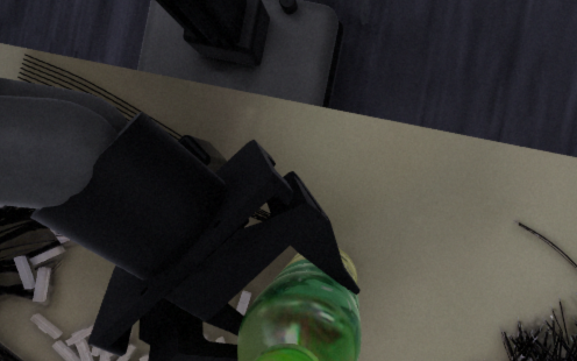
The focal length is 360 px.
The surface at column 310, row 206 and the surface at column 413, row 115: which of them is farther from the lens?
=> The surface at column 413, row 115.
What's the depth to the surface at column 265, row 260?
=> About 15.9 cm.
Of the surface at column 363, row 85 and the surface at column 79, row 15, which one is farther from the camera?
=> The surface at column 79, row 15.
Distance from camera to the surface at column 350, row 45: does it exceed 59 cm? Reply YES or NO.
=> YES.
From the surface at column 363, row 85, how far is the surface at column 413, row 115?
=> About 17.5 cm.
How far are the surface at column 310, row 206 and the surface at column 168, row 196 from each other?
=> About 5.5 cm.
